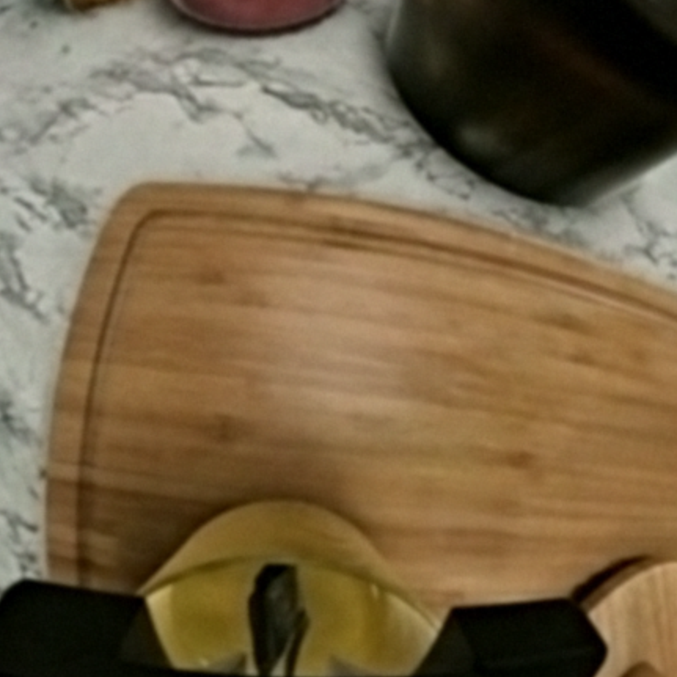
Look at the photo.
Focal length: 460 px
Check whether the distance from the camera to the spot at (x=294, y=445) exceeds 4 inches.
yes
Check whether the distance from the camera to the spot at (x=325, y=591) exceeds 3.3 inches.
yes
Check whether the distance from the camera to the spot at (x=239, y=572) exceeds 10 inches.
no
